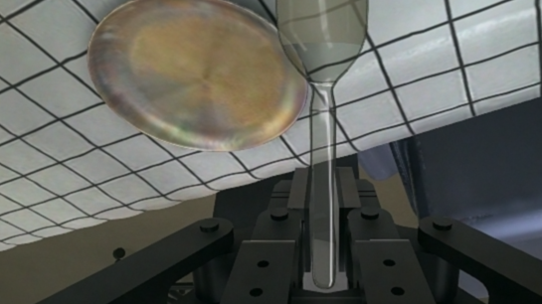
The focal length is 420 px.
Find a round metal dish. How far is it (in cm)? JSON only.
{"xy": [138, 53], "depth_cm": 25.9}
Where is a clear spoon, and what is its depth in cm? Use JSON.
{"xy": [335, 40], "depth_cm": 14.0}
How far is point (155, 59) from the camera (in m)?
0.26
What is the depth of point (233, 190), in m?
0.50
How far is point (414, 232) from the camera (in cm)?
11.6
